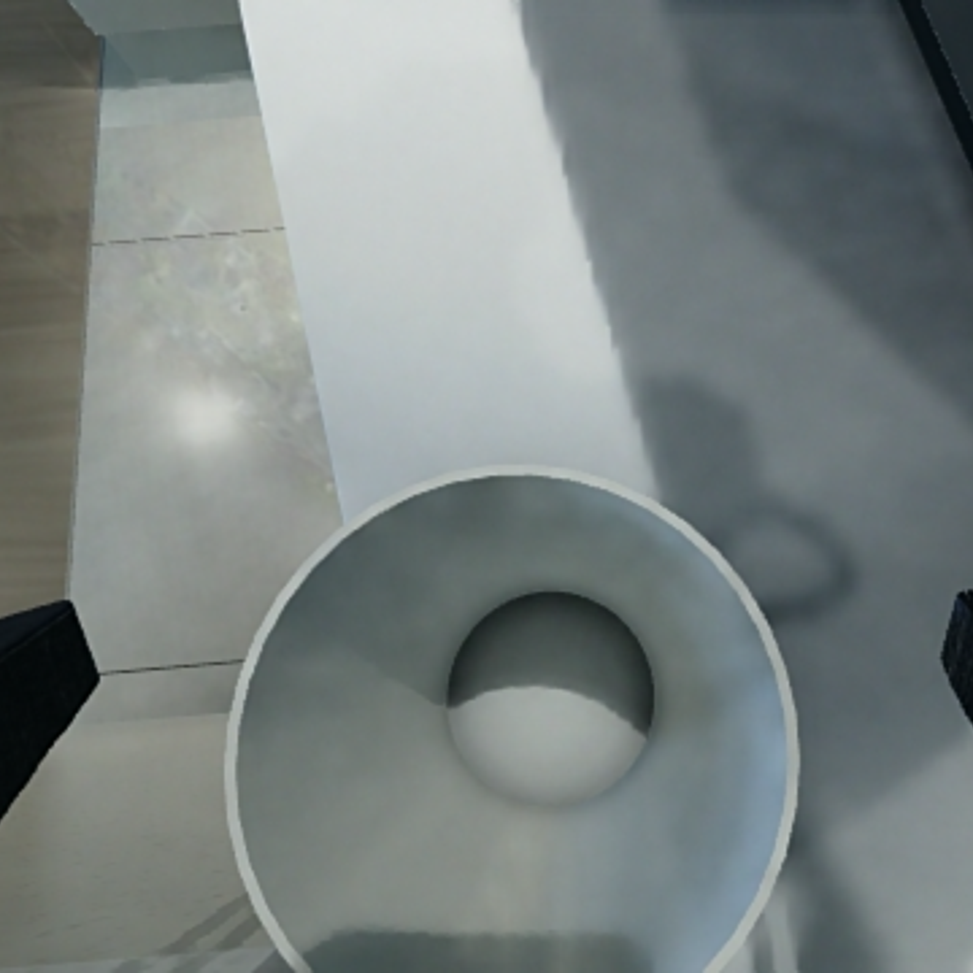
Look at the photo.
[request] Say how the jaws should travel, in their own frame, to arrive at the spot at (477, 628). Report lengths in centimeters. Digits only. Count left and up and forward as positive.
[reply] [2.4, -5.9, 8.1]
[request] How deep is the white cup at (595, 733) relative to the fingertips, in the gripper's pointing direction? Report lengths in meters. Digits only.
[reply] 0.065
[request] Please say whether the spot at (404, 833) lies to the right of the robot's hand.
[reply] No.
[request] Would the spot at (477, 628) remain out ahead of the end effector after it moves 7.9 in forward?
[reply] No.
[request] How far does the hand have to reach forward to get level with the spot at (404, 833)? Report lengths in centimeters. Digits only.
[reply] 2.1
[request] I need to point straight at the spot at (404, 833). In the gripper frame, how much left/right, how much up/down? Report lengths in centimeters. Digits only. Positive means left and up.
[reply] [2.9, -6.0]
